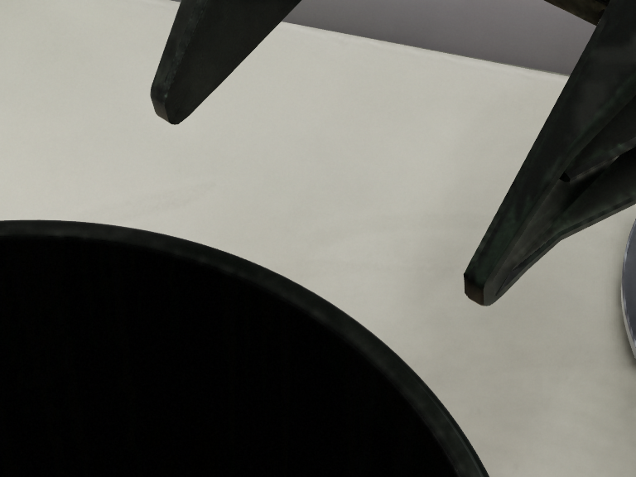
Q: From this vantage point, how far off is the spot at column 283, row 180? Reply in plain English.
A: The camera sees the spot at column 283, row 180 at a depth of 33.4 inches.
Q: If I'm looking through this camera, how far away is the spot at column 390, row 352? Reply in plain English.
A: Seen from the camera, the spot at column 390, row 352 lies at a depth of 15.8 inches.
Q: Please identify which of the spot at column 619, row 464 and the spot at column 38, row 184 is nearest the camera. Reply in plain English.
A: Weighing the spot at column 619, row 464 against the spot at column 38, row 184 for camera distance, the nearer is the spot at column 619, row 464.
Q: Depth-wise, which is further back, the spot at column 487, row 343 or the spot at column 193, row 310? Reply in plain English.
A: Checking the spot at column 487, row 343 against the spot at column 193, row 310, the farther from the camera turns out to be the spot at column 487, row 343.
Q: the camera and the spot at column 556, row 289 more than 10 inches apart?
A: Yes
